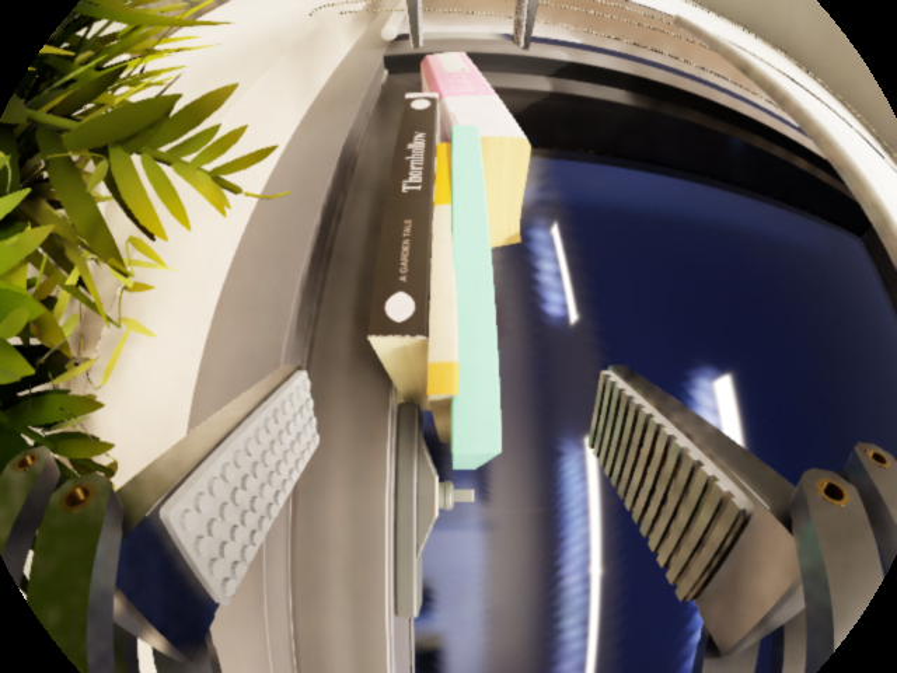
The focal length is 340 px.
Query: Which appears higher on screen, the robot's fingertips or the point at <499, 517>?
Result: The robot's fingertips
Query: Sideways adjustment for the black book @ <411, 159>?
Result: Left by 0.9 inches
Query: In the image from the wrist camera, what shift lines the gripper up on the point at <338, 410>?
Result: Left by 2.4 inches and down by 1.8 inches
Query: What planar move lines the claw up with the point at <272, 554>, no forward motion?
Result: Left by 3.3 inches and down by 3.6 inches
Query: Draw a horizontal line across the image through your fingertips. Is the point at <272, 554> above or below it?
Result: Below
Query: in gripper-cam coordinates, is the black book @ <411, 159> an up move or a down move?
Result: Up
